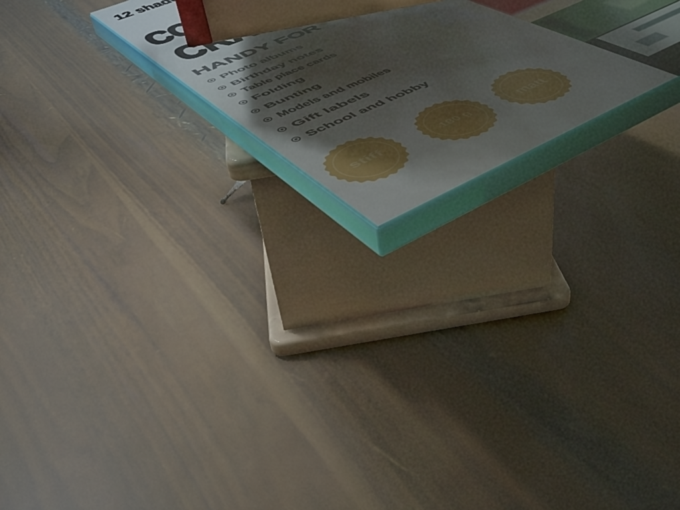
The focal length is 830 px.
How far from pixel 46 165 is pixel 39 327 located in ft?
0.602

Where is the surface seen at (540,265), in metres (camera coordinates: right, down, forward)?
(0.097, 0.005, 0.401)

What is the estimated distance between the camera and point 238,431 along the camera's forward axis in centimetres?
37.2

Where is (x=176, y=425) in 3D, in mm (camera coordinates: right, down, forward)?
(-75, 78, 380)

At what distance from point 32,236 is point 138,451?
0.209 m

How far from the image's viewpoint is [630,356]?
379mm

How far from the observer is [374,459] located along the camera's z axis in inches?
13.82

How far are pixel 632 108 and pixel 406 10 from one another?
0.140m

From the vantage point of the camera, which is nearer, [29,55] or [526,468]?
[526,468]

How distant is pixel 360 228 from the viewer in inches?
11.01

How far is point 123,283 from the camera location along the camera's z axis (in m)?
0.471

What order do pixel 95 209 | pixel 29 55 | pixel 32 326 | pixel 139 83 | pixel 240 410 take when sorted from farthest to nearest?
1. pixel 29 55
2. pixel 139 83
3. pixel 95 209
4. pixel 32 326
5. pixel 240 410

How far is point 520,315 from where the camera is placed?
40.7 centimetres

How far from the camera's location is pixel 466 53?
36.3cm

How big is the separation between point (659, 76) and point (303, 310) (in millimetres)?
189

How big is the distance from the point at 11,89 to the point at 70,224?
24.5 centimetres

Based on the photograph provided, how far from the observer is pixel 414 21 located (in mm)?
399

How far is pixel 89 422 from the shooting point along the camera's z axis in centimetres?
38.8

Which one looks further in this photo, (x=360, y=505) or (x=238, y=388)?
(x=238, y=388)

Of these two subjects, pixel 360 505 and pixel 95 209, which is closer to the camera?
pixel 360 505

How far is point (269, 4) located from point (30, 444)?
22.7cm

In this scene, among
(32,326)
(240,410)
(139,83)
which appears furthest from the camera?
(139,83)

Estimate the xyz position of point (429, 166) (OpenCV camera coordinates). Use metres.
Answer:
(0.032, -0.031, 0.294)
